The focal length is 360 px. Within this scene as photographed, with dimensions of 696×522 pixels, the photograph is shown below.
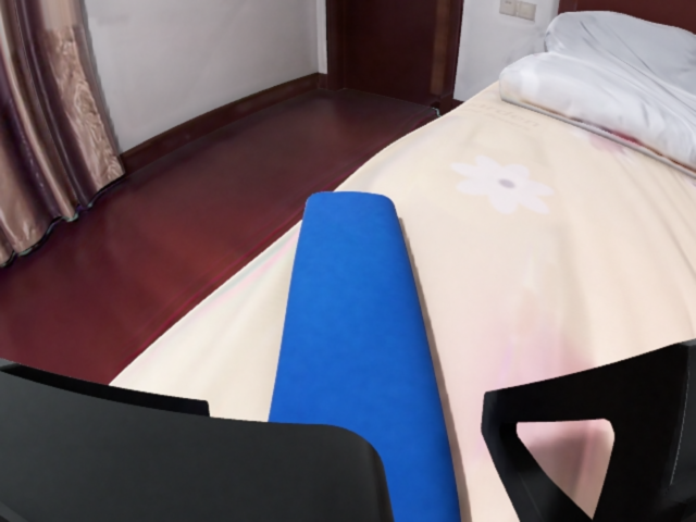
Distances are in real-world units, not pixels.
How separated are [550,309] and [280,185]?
3.910 ft

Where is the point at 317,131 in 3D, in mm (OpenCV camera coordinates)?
(-151, -633, 1660)

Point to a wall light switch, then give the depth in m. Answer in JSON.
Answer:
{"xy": [506, 7], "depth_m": 1.268}

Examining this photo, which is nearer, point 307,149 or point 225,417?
point 225,417

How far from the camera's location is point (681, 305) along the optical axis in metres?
0.202

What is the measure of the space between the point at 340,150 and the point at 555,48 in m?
0.973

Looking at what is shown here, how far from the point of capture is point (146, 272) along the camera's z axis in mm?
957

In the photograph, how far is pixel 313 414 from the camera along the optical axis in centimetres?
12.9

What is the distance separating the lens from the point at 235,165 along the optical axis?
1.414m

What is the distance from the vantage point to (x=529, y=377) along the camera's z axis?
16.9cm

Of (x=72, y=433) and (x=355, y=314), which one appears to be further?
(x=355, y=314)

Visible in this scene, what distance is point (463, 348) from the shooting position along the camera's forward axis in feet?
0.606

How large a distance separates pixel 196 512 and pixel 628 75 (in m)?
0.921

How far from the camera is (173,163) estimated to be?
1463 mm

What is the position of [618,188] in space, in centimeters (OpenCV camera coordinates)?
(31.5, -8.4, 32.8)

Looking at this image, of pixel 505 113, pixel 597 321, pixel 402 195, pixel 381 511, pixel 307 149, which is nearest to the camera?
pixel 381 511

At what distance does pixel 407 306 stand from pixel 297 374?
0.064 meters

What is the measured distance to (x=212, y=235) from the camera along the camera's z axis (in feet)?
3.539
